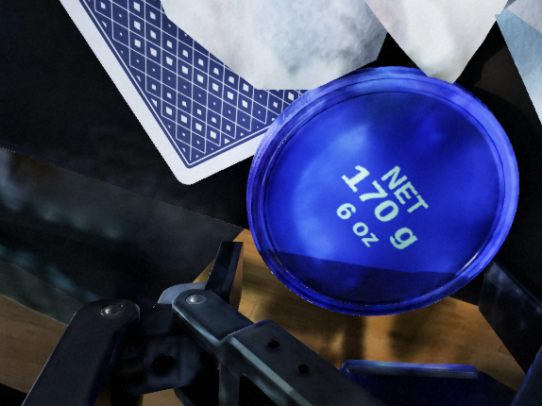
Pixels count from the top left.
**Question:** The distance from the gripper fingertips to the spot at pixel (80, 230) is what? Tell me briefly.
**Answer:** 41.0 cm, roughly.

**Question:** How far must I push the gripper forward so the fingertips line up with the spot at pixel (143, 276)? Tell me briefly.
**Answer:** Still 31.4 cm.

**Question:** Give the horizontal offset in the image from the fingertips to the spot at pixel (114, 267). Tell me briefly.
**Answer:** For the spot at pixel (114, 267): 22.4 cm to the left.

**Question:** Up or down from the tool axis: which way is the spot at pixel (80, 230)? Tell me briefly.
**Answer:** It's down in the gripper's frame.

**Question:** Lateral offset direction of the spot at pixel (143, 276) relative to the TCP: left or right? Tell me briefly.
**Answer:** Left for the spot at pixel (143, 276).

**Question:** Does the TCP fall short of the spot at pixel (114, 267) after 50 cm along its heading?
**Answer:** No

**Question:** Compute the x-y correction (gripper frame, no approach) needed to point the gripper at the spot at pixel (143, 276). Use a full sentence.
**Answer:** The gripper should go 19.3 cm to the left and 16.5 cm down.

